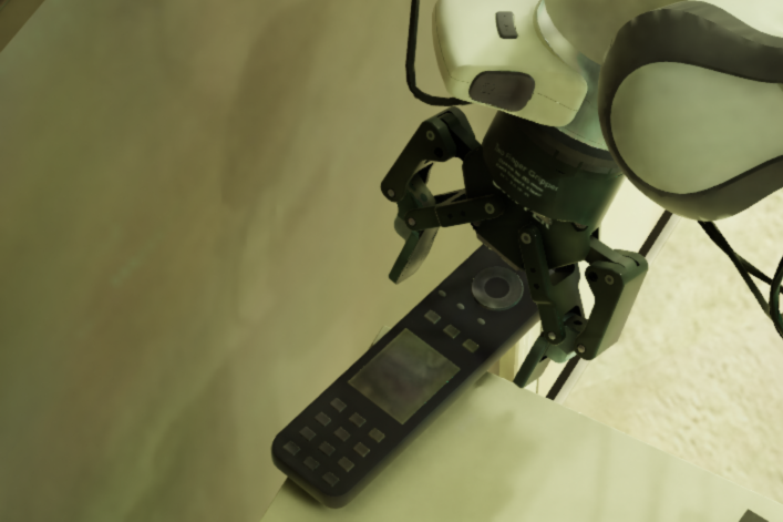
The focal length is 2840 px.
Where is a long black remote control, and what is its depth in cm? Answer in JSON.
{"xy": [416, 369], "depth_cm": 154.1}
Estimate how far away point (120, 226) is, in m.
1.394
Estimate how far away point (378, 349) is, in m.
1.548
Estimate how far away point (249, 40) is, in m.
1.445
